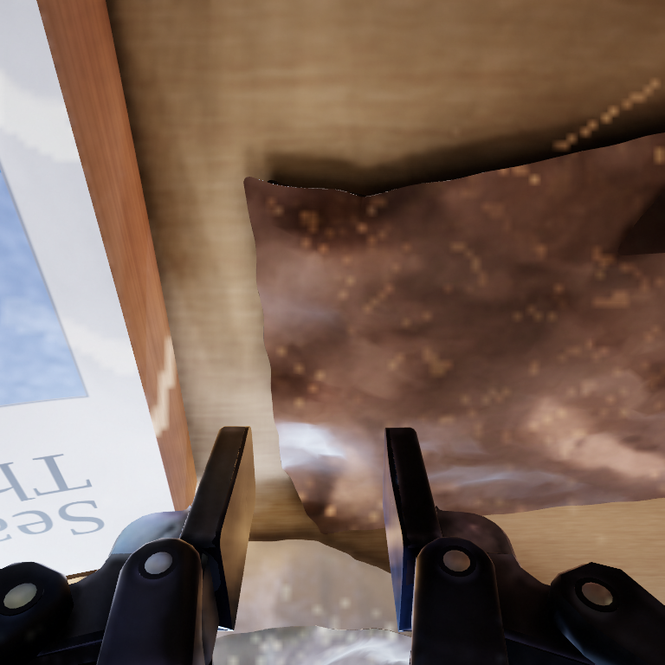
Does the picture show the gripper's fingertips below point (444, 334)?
Yes
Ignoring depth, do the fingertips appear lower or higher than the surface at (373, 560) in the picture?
Higher
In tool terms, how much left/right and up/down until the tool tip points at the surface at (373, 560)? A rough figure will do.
Right: 2 centimetres, down: 8 centimetres
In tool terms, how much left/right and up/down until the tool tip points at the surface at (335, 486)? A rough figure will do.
Right: 0 centimetres, down: 2 centimetres
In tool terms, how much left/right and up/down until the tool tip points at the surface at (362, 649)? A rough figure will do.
Right: 1 centimetre, down: 9 centimetres
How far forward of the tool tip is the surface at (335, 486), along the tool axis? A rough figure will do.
2 centimetres
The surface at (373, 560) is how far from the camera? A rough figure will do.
20 centimetres
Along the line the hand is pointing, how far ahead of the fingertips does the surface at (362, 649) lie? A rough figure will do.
2 centimetres
